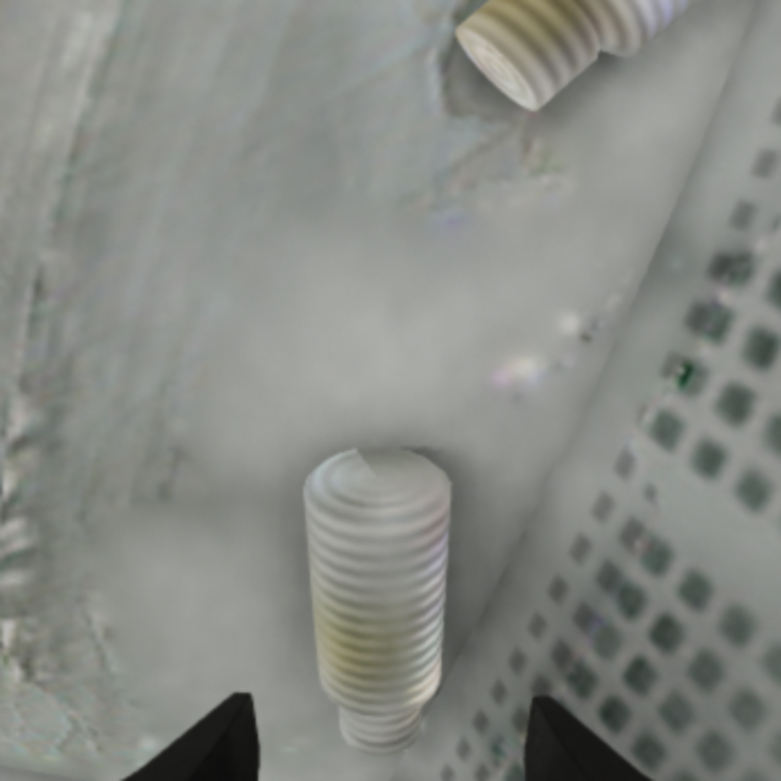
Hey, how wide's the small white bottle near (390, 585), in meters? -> 0.027 m
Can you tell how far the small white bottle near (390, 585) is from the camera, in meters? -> 0.139 m
